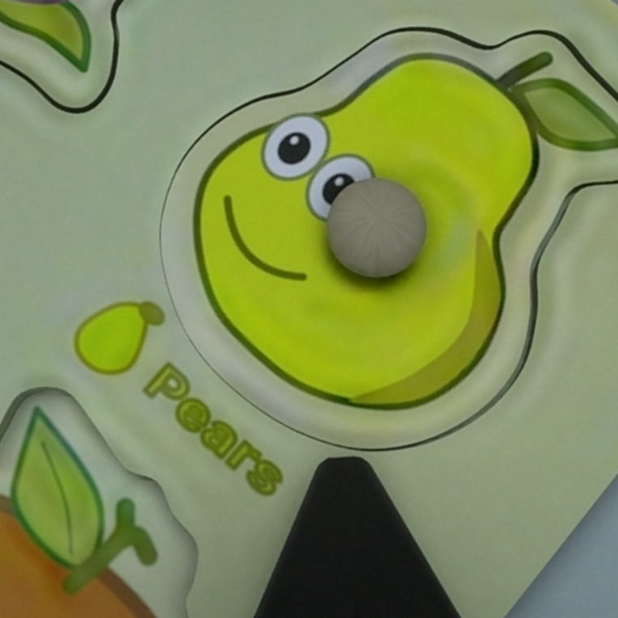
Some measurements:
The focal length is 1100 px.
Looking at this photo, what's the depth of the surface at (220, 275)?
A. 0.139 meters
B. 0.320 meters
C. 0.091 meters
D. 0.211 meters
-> A.
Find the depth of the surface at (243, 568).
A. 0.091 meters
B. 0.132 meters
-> B.
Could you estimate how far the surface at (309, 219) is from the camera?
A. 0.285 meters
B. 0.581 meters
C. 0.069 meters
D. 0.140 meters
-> D.
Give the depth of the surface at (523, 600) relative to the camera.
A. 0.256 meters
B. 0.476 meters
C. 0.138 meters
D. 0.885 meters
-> C.
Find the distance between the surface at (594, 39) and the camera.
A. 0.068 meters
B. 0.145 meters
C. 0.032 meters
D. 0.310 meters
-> B.
